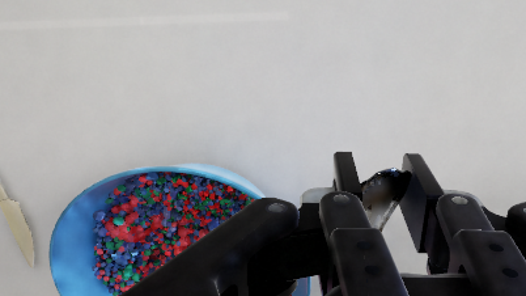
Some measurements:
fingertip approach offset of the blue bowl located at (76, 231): 10.9 centimetres
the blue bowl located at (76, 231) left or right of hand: Left
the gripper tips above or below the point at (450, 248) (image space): Above
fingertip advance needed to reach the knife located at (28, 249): 15.8 centimetres
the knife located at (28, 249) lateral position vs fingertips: 25.4 centimetres left
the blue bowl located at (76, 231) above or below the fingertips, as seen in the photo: Below
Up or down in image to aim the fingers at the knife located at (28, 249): Down
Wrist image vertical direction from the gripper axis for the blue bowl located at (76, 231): Down
